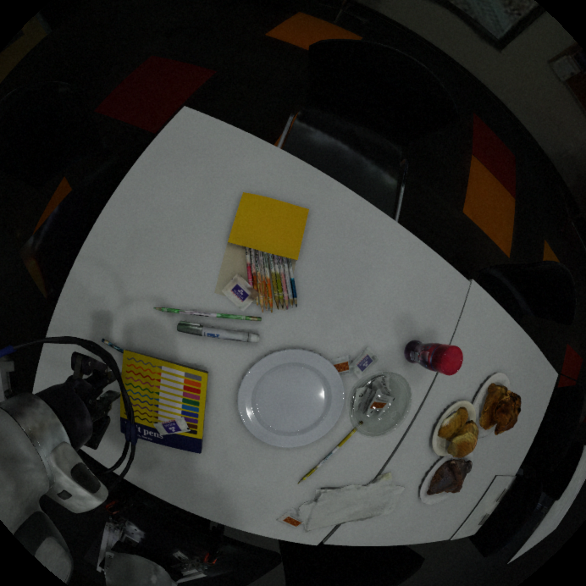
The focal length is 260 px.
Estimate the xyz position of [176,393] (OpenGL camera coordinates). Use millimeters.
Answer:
(-193, -168, -378)

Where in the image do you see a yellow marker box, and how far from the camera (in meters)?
(162, 378), 0.376 meters

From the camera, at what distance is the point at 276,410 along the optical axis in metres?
0.422

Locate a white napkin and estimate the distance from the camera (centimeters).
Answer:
(353, 507), 43.8 centimeters

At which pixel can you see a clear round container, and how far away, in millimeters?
[389,398], 371 millimeters

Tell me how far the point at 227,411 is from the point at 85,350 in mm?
296

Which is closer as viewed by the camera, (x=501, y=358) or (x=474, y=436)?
(x=474, y=436)

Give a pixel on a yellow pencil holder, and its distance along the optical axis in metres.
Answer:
(274, 224), 0.425 metres

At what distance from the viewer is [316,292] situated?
44.4cm

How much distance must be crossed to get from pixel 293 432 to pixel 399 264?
0.375 meters

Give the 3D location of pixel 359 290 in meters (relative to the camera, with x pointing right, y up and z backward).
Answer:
(0.120, 0.005, -0.457)

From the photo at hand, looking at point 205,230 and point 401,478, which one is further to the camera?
point 401,478

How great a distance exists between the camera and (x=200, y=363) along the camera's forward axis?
406 mm

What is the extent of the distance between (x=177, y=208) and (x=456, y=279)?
1.945 ft

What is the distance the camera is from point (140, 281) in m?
0.394

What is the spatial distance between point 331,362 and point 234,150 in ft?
1.412

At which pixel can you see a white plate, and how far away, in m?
[281,380], 0.426 m

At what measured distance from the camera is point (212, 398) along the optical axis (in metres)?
0.407

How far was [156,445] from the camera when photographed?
0.383 meters

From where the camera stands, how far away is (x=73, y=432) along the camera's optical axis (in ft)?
0.525

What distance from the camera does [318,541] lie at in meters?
0.424

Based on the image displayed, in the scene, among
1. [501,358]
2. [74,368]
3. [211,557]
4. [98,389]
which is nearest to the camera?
[74,368]
